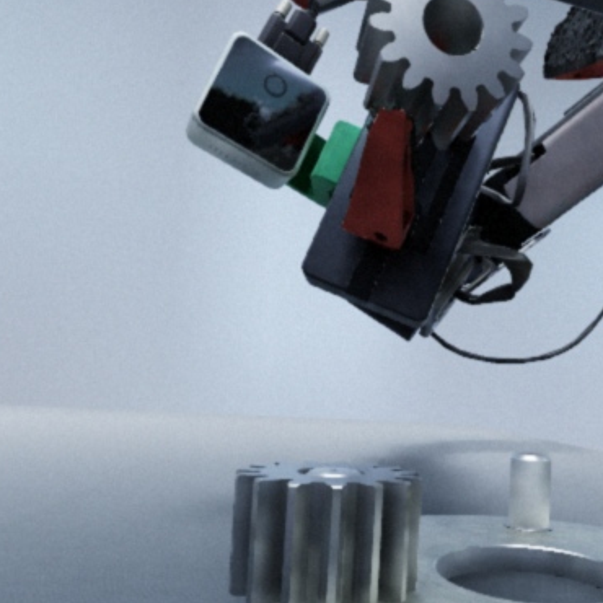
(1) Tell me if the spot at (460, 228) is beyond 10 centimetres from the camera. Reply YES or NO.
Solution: YES
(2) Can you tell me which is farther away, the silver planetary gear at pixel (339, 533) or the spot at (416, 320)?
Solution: the spot at (416, 320)
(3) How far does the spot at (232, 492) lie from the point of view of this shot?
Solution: 28.8 centimetres
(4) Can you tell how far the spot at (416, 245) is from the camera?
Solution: 21.8 centimetres
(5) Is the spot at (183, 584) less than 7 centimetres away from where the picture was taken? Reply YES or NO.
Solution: NO
